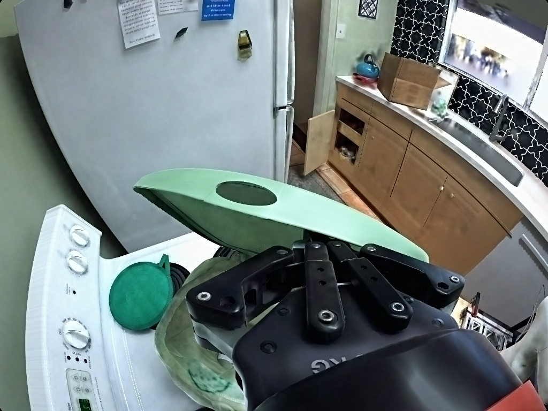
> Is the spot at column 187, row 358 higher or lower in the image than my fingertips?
lower
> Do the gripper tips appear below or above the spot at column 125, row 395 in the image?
above
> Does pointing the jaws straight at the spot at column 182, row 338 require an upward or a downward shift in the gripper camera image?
down
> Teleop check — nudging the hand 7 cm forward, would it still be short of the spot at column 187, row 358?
no
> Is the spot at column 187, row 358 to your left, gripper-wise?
yes
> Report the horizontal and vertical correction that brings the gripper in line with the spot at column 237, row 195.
left: 5.7 cm / up: 1.7 cm
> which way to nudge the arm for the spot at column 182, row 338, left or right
left
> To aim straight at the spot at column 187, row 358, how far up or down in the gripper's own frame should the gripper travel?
down: 21.5 cm
